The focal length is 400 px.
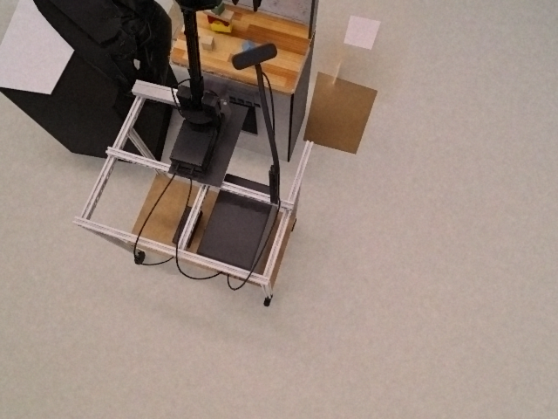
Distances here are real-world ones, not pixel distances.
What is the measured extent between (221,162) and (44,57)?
2.299ft

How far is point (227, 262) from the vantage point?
1.11m

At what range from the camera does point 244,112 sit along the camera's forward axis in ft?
3.75

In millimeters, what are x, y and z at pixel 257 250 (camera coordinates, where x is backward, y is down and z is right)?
(-1121, 113, -59)

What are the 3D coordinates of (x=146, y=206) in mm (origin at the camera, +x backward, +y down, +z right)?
(-1464, -11, -479)

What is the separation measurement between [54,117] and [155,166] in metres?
0.55

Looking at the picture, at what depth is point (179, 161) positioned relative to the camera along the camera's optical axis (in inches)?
40.86

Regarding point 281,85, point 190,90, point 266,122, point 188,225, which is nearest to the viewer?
point 266,122

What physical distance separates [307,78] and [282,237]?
2.139 feet

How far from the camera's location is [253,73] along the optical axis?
1.20 m

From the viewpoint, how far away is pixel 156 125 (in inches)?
63.05

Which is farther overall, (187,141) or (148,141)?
(148,141)

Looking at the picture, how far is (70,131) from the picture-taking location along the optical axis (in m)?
1.48

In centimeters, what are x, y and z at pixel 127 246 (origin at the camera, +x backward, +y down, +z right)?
(-141.0, 12.9, -52.8)

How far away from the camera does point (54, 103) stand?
127.9cm

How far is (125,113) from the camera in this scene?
4.297ft

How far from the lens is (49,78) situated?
1.25 meters

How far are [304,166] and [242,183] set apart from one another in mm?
187

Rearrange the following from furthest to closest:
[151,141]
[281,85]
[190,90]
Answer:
[151,141] → [281,85] → [190,90]

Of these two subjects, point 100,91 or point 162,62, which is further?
point 162,62

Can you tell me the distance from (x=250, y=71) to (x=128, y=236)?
589mm

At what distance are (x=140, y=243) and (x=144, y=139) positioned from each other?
586mm

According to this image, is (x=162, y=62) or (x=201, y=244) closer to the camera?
(x=201, y=244)
